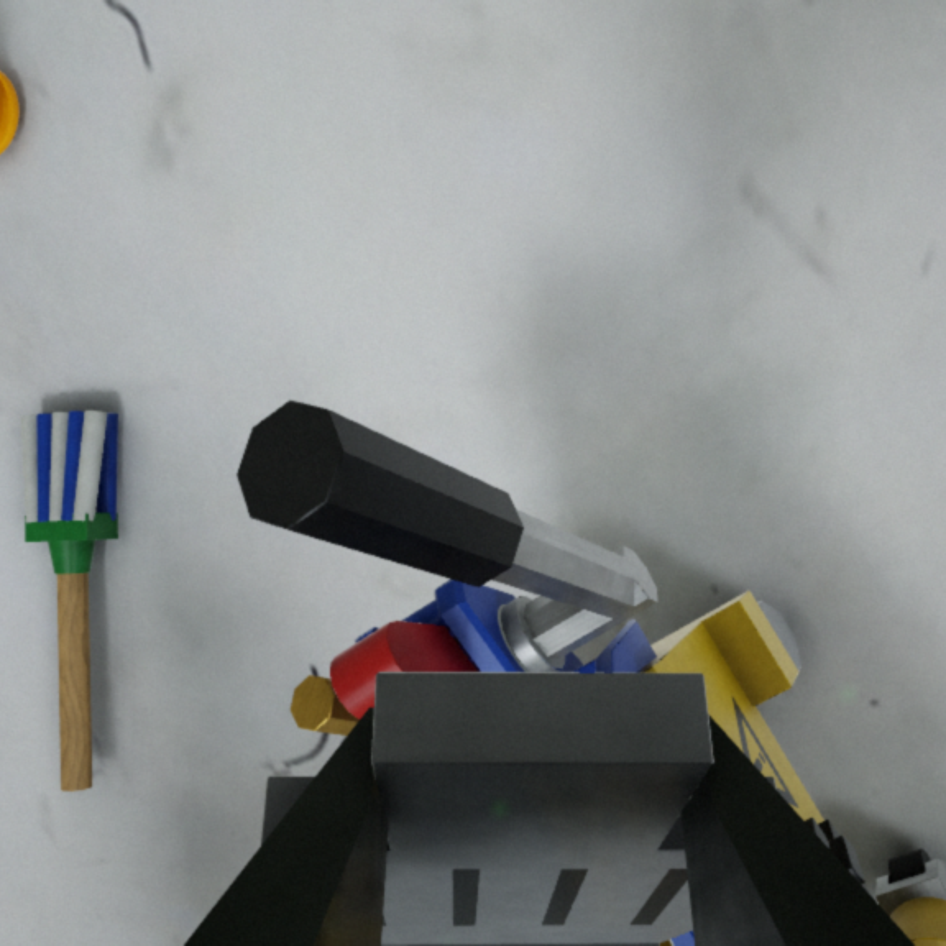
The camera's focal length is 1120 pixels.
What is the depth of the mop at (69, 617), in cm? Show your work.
Physical size ≈ 15.5 cm
Edge pixels: (69, 410), (69, 791)
Apparent size = 791 − 410 = 381 px
Distance = focal length × physical size ÷ apparent size = 1120 × 15.5 ÷ 381 = 45.6 cm
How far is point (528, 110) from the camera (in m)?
0.404
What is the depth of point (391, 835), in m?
0.110
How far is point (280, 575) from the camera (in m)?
0.447
